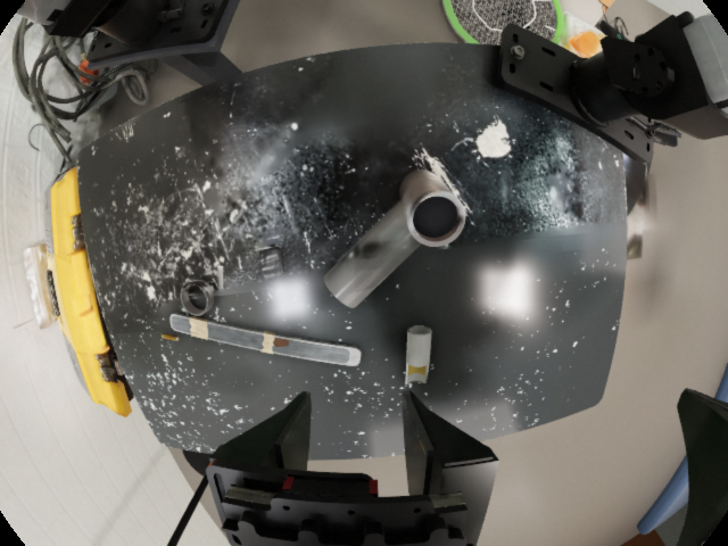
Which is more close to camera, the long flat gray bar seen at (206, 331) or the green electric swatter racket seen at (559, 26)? The long flat gray bar
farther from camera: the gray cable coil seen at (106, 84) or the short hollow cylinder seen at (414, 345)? The gray cable coil
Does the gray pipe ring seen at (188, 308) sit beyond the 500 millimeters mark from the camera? Nope
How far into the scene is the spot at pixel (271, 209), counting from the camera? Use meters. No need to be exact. 0.24 meters
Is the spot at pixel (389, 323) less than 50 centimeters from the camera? Yep
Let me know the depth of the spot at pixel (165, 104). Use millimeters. 218 millimeters
